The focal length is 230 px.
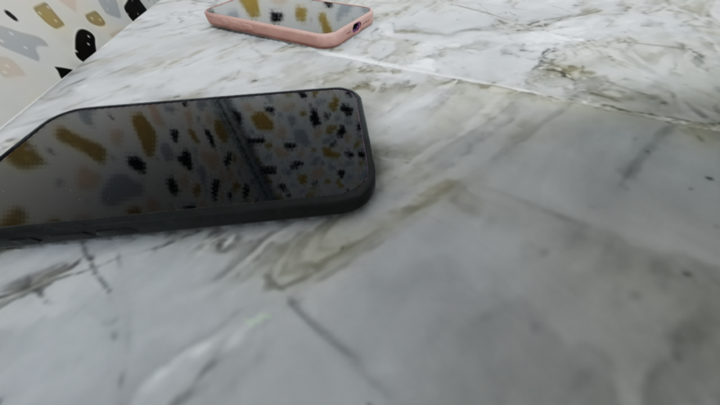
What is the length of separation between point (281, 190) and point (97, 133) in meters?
0.096

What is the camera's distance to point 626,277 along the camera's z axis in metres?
0.065

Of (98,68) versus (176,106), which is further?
(98,68)

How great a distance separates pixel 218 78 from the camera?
0.153 metres

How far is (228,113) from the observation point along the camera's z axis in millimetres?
106

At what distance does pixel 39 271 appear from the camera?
7.5cm

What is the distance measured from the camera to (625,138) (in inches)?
3.88

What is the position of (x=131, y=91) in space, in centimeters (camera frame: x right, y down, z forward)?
(-15.0, -7.3, 14.8)

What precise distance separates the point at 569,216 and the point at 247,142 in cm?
12.3

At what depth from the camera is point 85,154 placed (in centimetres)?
9.1

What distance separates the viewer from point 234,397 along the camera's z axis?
0.174ft

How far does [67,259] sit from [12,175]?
44mm

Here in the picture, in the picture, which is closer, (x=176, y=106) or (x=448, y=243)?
(x=448, y=243)

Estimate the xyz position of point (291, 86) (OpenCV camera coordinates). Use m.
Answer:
(-0.043, -0.072, 0.141)

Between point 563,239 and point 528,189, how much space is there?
2.1cm

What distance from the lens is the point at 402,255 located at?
0.072 m
